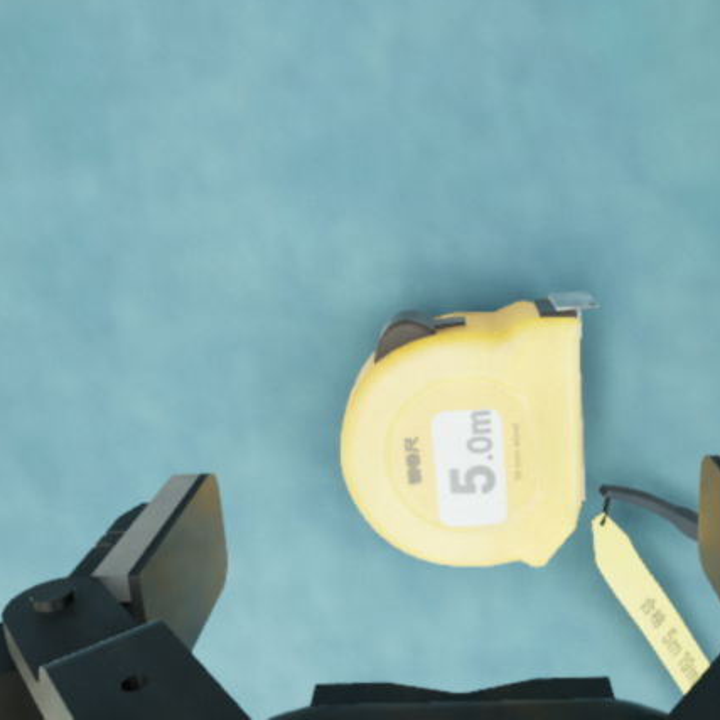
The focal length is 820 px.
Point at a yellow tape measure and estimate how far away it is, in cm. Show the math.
Location: (424, 429)
Edges: (456, 566), (473, 312)
Apparent span = √((473 − 456)² + (566 − 312)²) = 255 px
Actual span ≈ 6.5 cm
Depth = focal length × actual span / apparent span = 820 × 6.5 / 255 = 20.9 cm
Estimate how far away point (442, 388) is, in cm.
19.6
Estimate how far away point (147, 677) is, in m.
0.078
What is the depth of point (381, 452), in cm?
20.0
